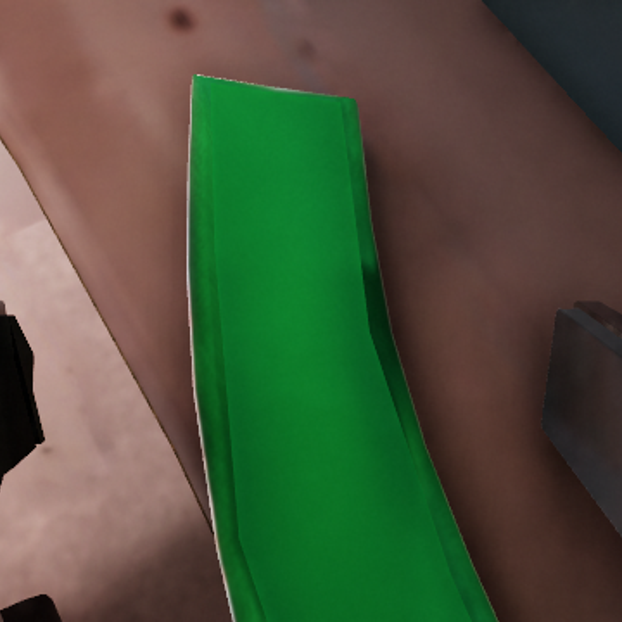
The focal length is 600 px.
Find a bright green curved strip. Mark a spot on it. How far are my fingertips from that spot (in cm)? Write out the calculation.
Where the fingertips would meet: at (298, 370), depth ≈ 8.5 cm
Bright green curved strip: at (351, 462), depth ≈ 7.8 cm
Ahead = object depth − fingertip depth = 7.8 − 8.5 = -0.7 cm
Right of the fingertips ≈ 0.8 cm
Down from the fingertips ≈ 1.1 cm
Distance = √(ahead² + right² + down²) = √((-0.7)² + 0.8² + 1.1²) = 1.5 cm
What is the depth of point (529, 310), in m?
0.104
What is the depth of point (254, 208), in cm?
9.2
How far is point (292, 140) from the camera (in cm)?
9.7
